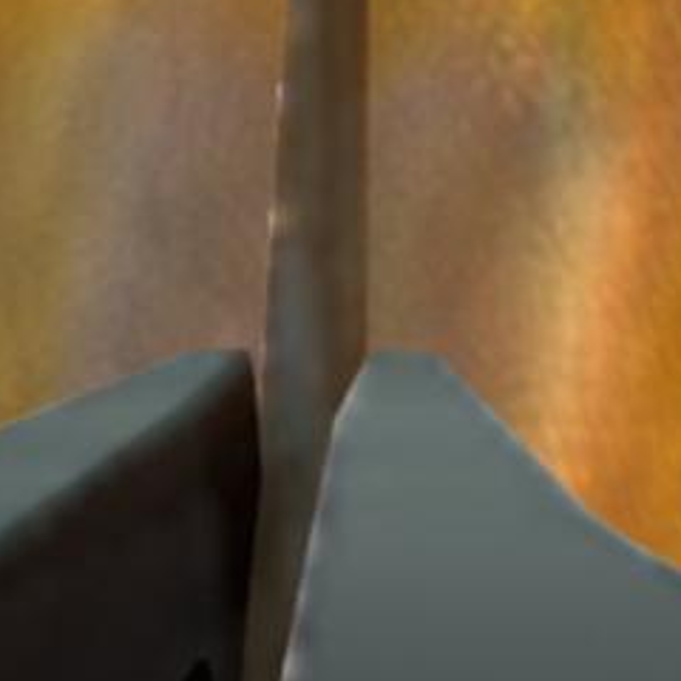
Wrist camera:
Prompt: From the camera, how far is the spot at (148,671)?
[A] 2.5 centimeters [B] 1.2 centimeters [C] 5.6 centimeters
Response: [C] 5.6 centimeters

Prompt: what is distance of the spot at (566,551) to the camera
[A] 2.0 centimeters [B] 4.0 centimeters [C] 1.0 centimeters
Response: [B] 4.0 centimeters

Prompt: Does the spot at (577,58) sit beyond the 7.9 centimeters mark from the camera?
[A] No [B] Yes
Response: [B] Yes

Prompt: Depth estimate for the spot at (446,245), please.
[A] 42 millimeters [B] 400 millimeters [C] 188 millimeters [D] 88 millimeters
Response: [C] 188 millimeters

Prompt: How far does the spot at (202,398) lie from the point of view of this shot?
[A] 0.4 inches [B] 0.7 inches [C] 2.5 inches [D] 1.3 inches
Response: [C] 2.5 inches

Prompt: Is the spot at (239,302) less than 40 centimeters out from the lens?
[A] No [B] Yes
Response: [B] Yes

